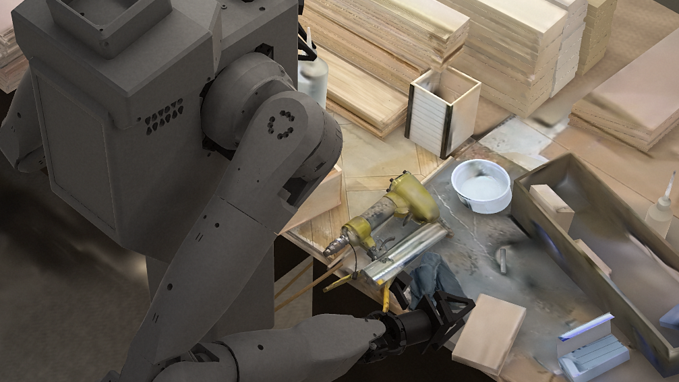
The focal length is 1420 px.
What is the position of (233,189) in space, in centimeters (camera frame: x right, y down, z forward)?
(-15.6, -0.2, 208.6)

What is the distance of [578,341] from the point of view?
8.523ft

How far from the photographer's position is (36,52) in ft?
6.748

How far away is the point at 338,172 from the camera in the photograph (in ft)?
9.173

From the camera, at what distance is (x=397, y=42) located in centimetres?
296.6

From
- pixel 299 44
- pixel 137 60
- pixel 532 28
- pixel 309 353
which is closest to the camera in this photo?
pixel 137 60

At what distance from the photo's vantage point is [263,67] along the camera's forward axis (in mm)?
2141

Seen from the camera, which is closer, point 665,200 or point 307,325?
point 307,325

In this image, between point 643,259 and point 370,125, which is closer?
point 643,259

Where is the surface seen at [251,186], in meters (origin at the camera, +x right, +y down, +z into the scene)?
(-0.129, -0.007, 2.076)

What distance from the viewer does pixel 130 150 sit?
2.060 meters

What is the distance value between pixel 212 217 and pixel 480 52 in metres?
1.123

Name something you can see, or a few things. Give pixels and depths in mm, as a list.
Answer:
- white slatted box (440,116): 2903 mm
- small wooden block (486,327): 2619 mm

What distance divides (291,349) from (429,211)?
2.054 feet

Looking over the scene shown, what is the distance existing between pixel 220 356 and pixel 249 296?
0.379m

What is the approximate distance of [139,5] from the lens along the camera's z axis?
6.423 feet

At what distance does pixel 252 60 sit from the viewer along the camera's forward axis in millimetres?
2142

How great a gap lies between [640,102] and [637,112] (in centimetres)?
3.1
